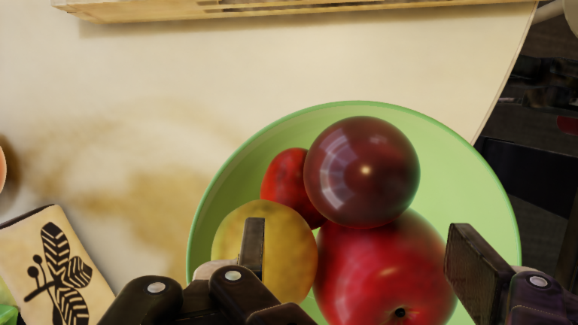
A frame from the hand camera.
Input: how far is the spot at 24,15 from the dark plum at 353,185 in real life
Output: About 221 millimetres.
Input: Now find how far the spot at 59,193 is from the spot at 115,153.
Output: About 44 millimetres.
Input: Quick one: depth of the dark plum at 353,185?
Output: About 198 millimetres.
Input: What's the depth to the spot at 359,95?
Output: About 282 millimetres.
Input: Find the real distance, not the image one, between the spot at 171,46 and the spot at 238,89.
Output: About 47 millimetres.
